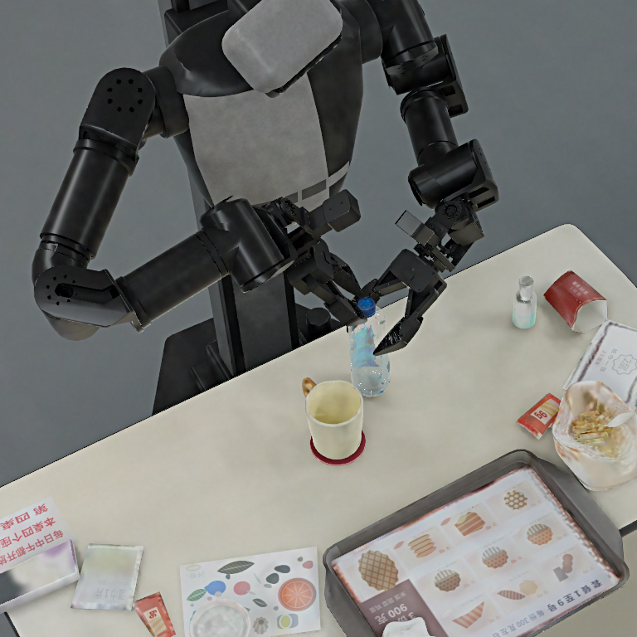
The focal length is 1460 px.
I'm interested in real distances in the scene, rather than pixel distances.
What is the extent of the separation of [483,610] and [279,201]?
68.5 centimetres

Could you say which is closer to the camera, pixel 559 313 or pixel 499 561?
pixel 499 561

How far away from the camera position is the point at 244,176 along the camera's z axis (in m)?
2.213

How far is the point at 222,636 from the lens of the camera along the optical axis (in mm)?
2064

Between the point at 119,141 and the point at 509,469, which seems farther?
the point at 509,469

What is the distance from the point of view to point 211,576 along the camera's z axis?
89.24 inches

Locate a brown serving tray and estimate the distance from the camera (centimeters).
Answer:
(343,610), 219.4 centimeters

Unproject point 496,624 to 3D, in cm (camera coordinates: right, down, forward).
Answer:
(26.6, 45.7, 218.0)

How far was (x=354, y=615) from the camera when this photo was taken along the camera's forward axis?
2187 mm

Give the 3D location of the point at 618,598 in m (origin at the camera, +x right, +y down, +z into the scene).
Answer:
(0.523, 0.489, 2.545)

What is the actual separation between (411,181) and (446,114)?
164 mm

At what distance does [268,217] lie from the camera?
211.5 centimetres

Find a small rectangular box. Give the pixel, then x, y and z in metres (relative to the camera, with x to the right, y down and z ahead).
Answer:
[52, 566], at (-0.414, 0.386, 2.271)

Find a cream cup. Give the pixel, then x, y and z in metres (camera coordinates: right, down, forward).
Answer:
[330, 431], at (0.019, 0.180, 2.314)

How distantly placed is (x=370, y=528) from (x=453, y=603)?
0.582 ft

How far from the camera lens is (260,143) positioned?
2166 millimetres

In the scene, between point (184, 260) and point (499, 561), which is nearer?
point (184, 260)

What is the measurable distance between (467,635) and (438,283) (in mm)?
567

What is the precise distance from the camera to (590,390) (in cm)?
238.5

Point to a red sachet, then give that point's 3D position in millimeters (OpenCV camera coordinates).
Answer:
(148, 608), at (-261, 444, 2233)

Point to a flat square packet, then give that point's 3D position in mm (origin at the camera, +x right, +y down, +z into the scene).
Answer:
(103, 585), at (-334, 415, 2259)

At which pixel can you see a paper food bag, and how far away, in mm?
(613,474), 2324 mm

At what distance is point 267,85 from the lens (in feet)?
6.577
